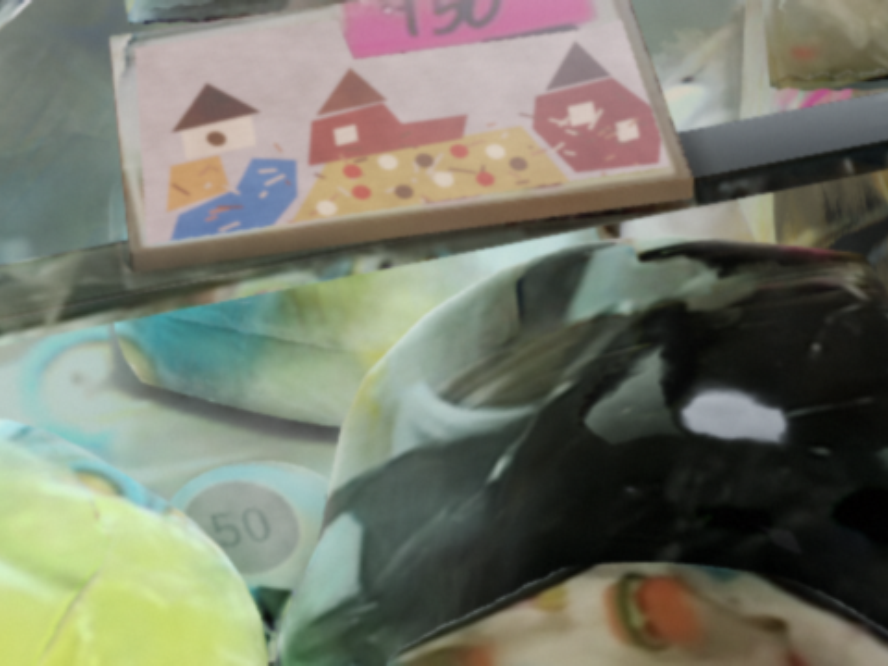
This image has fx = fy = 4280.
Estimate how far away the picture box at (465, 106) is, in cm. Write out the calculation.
True size ≈ 12.5 cm
Endpoints: (120, 153), (658, 81)
Apparent size = sqrt((658 - 120)^2 + (153 - 81)^2) = 543 px
Depth = focal length * true size / apparent size = 4280 * 12.5 / 543 = 98.5 cm
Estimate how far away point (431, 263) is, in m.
1.294
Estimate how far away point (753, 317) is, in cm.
114.9
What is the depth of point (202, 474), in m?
1.280
